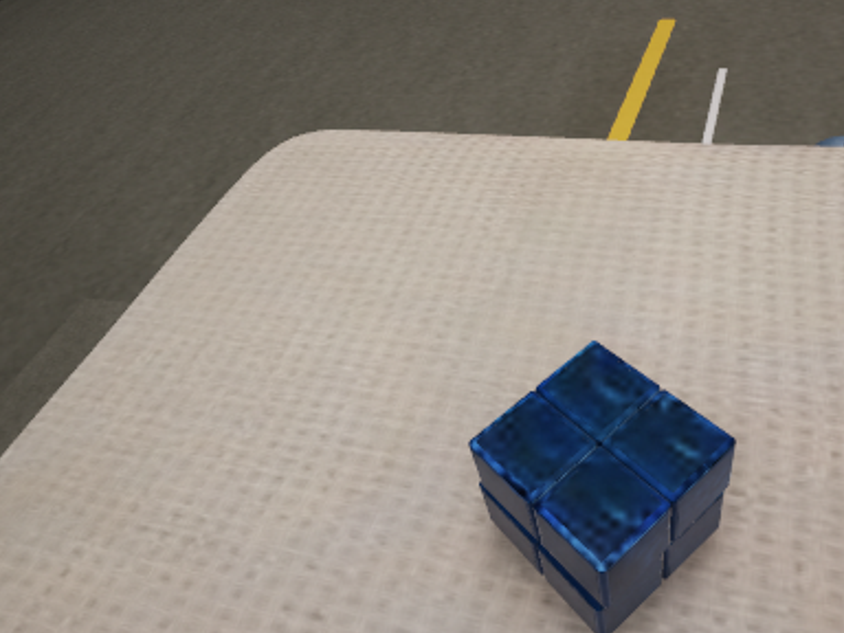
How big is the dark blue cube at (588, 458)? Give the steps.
Actual size ≈ 7.7 cm
Edge pixels: (525, 393), (686, 558)
Apparent size = √((686 - 525)² + (558 - 393)²) = 231 px
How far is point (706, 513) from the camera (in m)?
0.235
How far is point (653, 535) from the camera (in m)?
0.208
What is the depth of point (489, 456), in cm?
22.8
